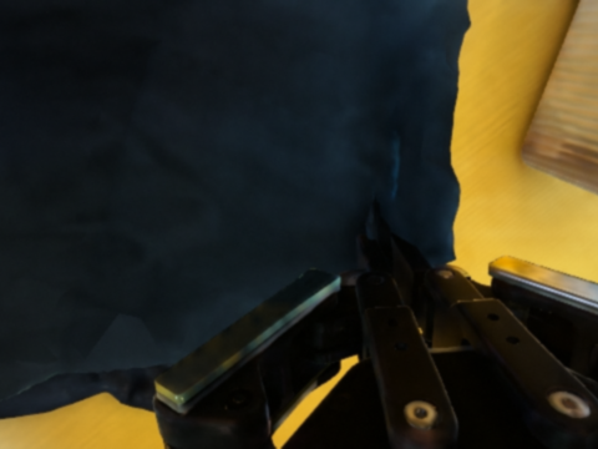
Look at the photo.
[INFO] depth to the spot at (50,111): 7 inches.
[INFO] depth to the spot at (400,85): 6 inches.
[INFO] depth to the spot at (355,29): 6 inches.
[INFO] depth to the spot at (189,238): 7 inches.
